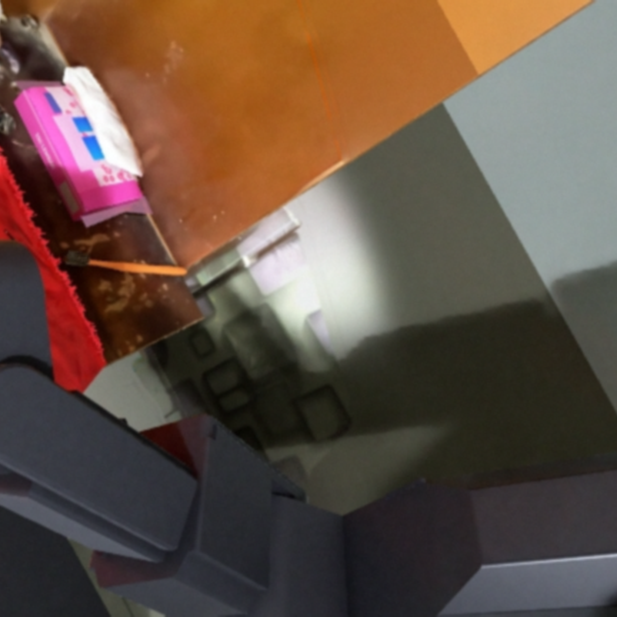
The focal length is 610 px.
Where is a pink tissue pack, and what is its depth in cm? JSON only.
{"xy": [54, 124], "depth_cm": 70.2}
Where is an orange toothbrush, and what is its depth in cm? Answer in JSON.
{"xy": [74, 256], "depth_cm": 66.9}
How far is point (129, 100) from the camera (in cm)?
78.5
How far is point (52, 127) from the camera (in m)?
0.70
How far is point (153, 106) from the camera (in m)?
0.77
